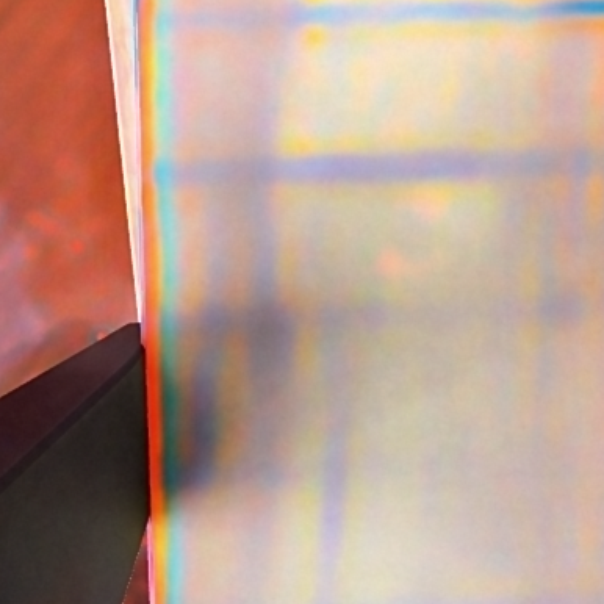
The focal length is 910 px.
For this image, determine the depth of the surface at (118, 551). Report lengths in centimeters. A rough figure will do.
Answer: The depth is 9 centimeters.
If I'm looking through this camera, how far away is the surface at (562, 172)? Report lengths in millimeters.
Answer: Roughly 95 millimeters from the viewpoint.
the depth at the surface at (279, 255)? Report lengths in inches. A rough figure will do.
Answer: 4 inches from the camera.
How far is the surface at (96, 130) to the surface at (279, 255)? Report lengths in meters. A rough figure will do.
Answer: I'd say 0.10 meters.
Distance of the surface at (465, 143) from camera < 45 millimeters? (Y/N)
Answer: N
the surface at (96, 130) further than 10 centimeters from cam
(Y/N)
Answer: Y
